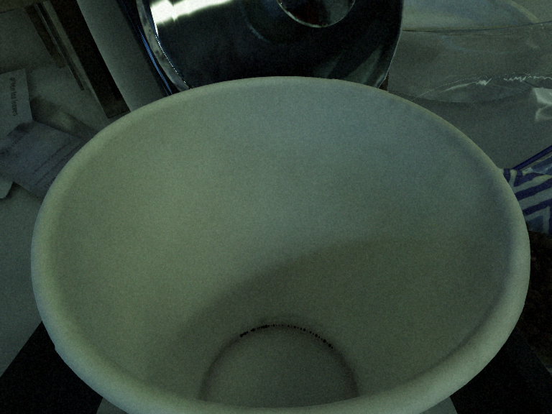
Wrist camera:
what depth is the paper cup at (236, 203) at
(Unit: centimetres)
Approximately 12.0 centimetres.
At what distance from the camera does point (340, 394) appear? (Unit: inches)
Approximately 5.7 inches.
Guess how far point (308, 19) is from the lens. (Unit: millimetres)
Approximately 147 millimetres.
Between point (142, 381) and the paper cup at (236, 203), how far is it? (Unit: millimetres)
Approximately 80 millimetres.
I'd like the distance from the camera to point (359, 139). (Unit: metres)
Approximately 0.101 metres.
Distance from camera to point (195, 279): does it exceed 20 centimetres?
Nope.
